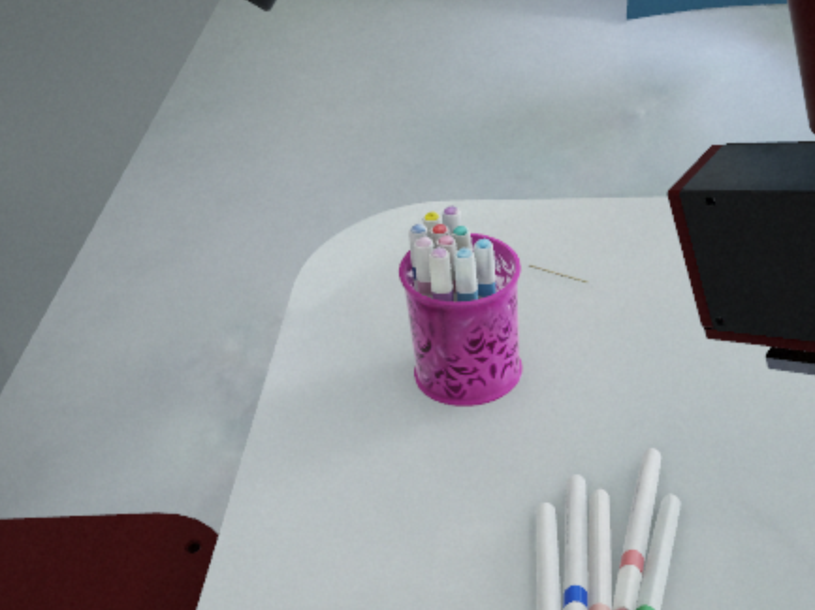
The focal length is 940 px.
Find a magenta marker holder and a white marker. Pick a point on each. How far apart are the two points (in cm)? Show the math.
Magenta marker holder: pixel (452, 337), depth ≈ 64.8 cm
White marker: pixel (627, 588), depth ≈ 55.2 cm
Gap across the image ≈ 18.1 cm
Depth gap = 64.8 - 55.2 = 9.6 cm
Straight-line distance = √(gap across the image² + depth gap²) = √(18.1² + 9.6²) = 20.5 cm
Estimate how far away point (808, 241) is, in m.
0.35
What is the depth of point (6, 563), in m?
0.70
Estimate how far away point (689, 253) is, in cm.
38.8
